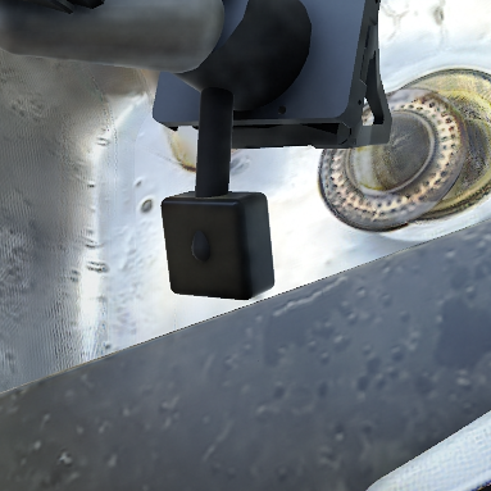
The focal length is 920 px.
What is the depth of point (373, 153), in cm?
50.7
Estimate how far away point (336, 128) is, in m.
0.389
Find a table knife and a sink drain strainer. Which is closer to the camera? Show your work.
Table knife: at (458, 464), depth ≈ 27.1 cm
Sink drain strainer: at (395, 199), depth ≈ 48.8 cm
Compare the depths: 27.1 < 48.8
Closer: table knife
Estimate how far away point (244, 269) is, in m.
0.365
